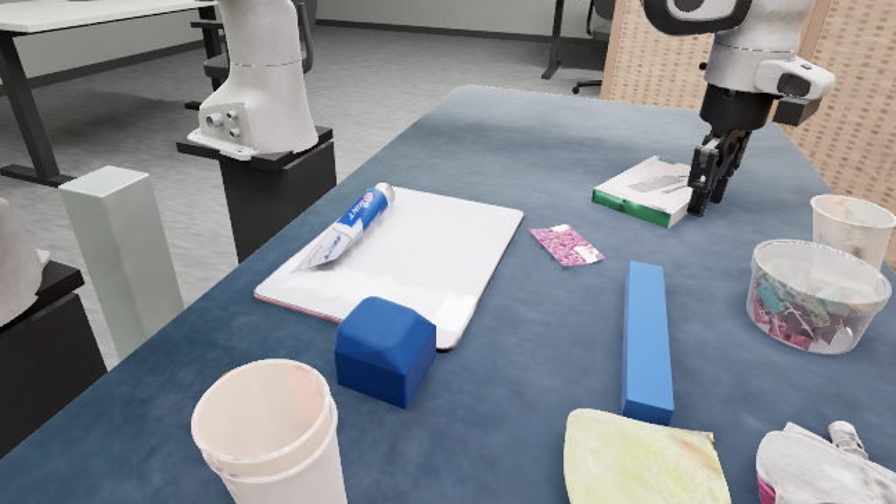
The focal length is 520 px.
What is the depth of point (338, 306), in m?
0.519
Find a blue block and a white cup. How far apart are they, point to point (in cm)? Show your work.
Blue block: pixel (391, 371), depth ≈ 40.0 cm
White cup: pixel (252, 402), depth ≈ 31.9 cm
Difference in the image plane ≈ 7.8 cm
Depth difference = 40.0 - 31.9 = 8.1 cm
Straight-line distance = sqrt(difference in the image plane^2 + depth difference^2) = sqrt(7.8^2 + 8.1^2) = 11.2 cm
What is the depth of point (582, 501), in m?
0.324
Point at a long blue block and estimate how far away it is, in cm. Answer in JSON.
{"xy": [644, 279], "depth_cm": 53.7}
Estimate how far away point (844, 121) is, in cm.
114.7
